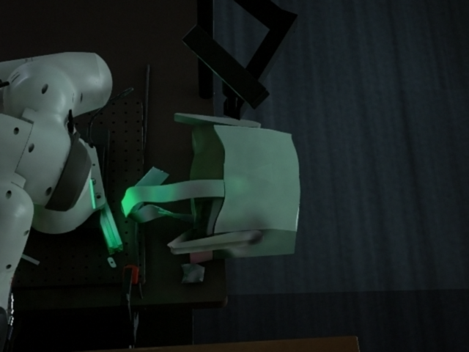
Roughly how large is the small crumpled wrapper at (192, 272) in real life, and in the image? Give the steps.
Actual size ~ 3.7 cm
Opposite edges: (184, 273), (203, 272)
Apparent size = sqrt((203 - 184)**2 + (273 - 272)**2) = 19 px
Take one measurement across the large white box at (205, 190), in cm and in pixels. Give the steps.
Actual size ~ 31.7 cm
Opposite edges: (137, 183), (299, 200)
Apparent size = sqrt((299 - 137)**2 + (200 - 183)**2) = 163 px
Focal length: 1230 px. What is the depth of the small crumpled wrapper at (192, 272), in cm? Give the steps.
Distance = focal length * actual size / apparent size = 1230 * 3.7 / 19 = 239.5 cm
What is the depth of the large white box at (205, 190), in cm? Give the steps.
Distance = focal length * actual size / apparent size = 1230 * 31.7 / 163 = 239.2 cm
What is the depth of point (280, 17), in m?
2.177
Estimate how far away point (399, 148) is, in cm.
354.7
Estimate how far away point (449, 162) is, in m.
3.518
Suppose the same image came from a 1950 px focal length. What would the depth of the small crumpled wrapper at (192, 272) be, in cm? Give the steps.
Distance = focal length * actual size / apparent size = 1950 * 3.7 / 19 = 379.7 cm
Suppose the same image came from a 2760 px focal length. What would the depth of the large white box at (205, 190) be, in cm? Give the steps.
Distance = focal length * actual size / apparent size = 2760 * 31.7 / 163 = 536.8 cm
